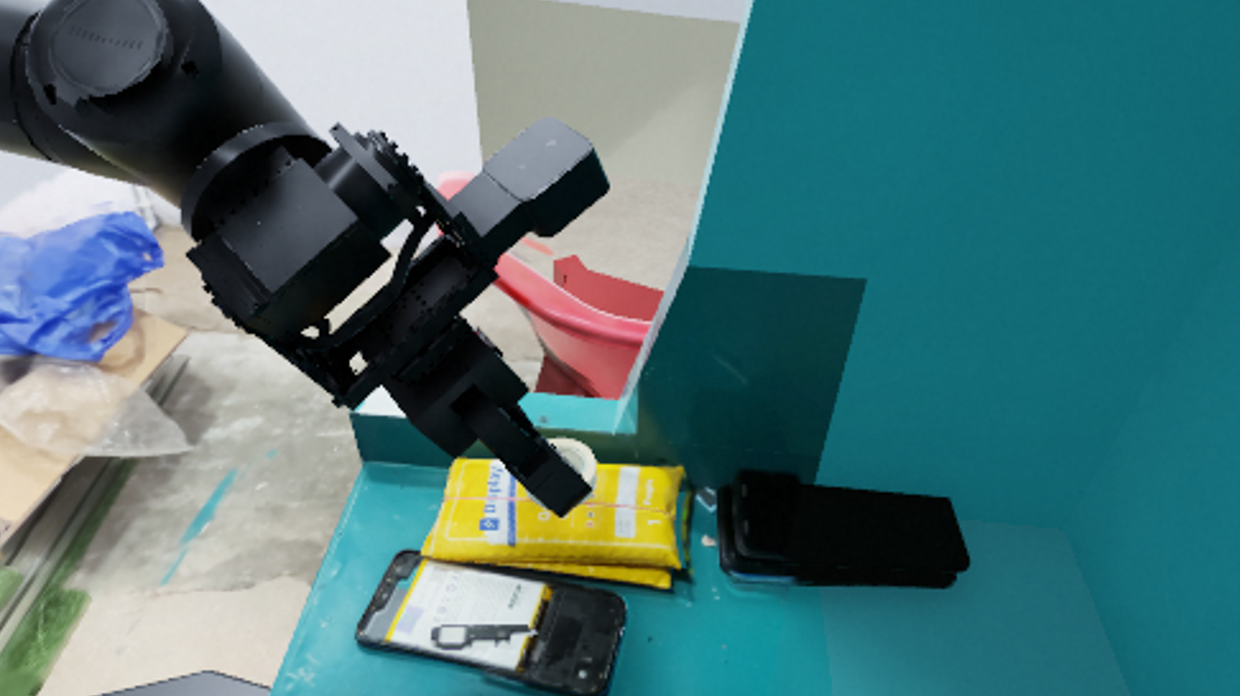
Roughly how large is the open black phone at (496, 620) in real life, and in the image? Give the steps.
Physical size ≈ 16.3 cm
Edge pixels: (375, 593), (617, 647)
Size in pixels = √((617 - 375)² + (647 - 593)²) = 248 px
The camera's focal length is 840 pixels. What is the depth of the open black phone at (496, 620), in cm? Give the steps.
Distance from the camera = focal length · physical size / size in pixels = 840 · 16.3 / 248 = 55.2 cm
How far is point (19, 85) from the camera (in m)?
0.349
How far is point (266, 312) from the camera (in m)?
0.340
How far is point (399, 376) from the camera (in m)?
0.404
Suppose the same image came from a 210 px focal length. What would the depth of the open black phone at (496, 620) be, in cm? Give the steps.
Distance from the camera = focal length · physical size / size in pixels = 210 · 16.3 / 248 = 13.8 cm
